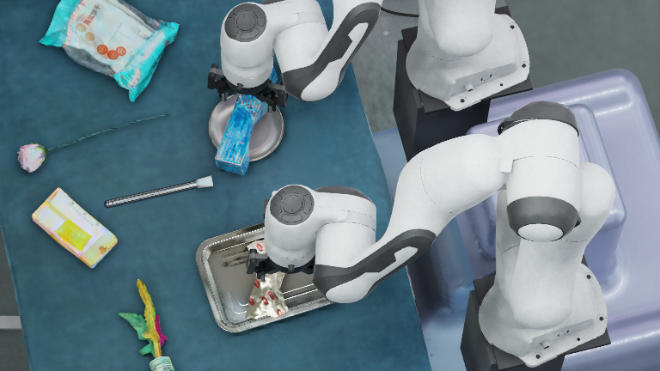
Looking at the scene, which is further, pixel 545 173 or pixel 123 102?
pixel 123 102

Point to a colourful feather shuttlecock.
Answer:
[152,326]

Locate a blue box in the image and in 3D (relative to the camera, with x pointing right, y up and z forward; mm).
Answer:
(241, 117), at (-157, 122, 4528)

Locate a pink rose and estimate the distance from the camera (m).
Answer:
[29, 154], 4.514 m

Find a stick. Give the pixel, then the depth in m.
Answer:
(119, 201), 4.517 m

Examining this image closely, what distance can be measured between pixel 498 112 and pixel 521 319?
0.941 m

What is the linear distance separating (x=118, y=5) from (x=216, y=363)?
0.698m

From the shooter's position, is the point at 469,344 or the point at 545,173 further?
the point at 469,344

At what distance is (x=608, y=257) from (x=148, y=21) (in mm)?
962

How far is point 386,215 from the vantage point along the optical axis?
14.849 ft

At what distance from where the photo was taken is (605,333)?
444.0cm

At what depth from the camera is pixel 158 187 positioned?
454.3cm

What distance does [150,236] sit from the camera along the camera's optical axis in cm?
450.9

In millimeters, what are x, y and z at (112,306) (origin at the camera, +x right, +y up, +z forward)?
(-383, -212, 4461)

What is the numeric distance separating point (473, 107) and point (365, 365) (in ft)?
1.824

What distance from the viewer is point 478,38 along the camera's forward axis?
4.252 metres

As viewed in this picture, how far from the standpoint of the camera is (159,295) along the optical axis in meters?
4.469

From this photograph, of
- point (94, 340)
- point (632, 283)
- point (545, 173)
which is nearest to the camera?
point (545, 173)

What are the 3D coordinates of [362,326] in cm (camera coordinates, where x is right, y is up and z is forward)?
(5.6, -24.8, 445.0)

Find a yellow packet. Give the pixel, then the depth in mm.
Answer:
(80, 233), 4488 mm

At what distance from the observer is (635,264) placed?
487.1 cm

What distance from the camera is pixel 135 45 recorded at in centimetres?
459.5
